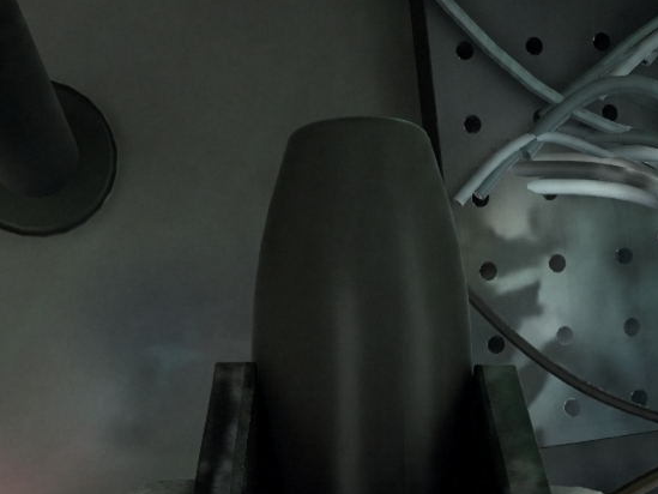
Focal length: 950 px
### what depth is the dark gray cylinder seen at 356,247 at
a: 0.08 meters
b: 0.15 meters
b

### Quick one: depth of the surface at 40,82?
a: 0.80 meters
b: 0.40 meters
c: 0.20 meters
c

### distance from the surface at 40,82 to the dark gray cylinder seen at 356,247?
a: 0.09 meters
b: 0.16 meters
a

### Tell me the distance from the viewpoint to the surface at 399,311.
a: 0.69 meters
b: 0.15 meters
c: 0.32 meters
b

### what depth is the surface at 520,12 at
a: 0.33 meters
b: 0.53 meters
a

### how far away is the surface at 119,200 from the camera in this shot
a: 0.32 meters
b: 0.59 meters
a

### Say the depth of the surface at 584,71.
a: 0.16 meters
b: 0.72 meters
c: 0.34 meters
c

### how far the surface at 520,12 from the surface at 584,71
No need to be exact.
0.03 meters

